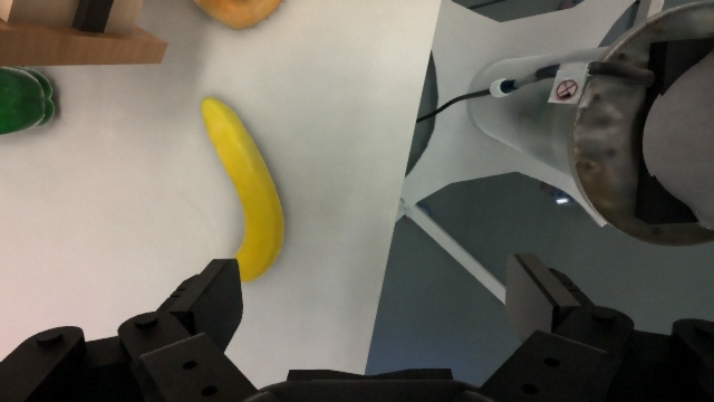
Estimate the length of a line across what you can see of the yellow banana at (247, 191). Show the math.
True size ≈ 16.3 cm
Opposite edges: (229, 108), (265, 271)
Size in the image = √((265 - 229)² + (271 - 108)²) = 167 px
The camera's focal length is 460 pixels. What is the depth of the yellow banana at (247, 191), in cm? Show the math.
Distance from the camera = focal length · true size / size in the image = 460 · 16.3 / 167 = 44.9 cm
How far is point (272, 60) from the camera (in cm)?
43.8
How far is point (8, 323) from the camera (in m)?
0.521
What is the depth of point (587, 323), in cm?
9.8
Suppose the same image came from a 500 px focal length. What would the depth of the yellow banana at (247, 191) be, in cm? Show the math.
Distance from the camera = focal length · true size / size in the image = 500 · 16.3 / 167 = 48.8 cm
